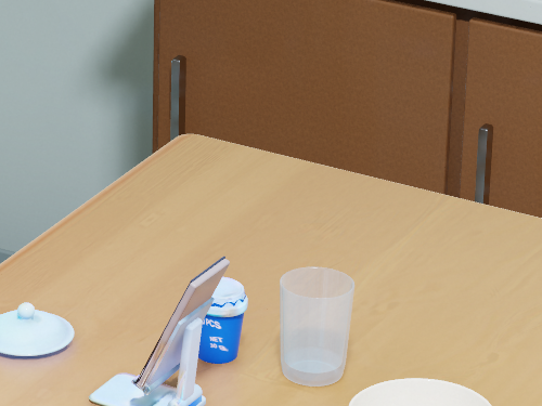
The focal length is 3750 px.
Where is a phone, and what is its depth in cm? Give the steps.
Location: (194, 291)
Edges: (148, 357), (225, 257)
Size in pixels = sqrt((225 - 148)**2 + (357 - 257)**2) = 126 px
Real size ~ 12.8 cm
Distance from the camera = focal length * real size / size in pixels = 3750 * 12.8 / 126 = 381.0 cm
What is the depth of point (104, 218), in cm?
423.2
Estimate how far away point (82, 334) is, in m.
3.985
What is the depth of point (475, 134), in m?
4.635
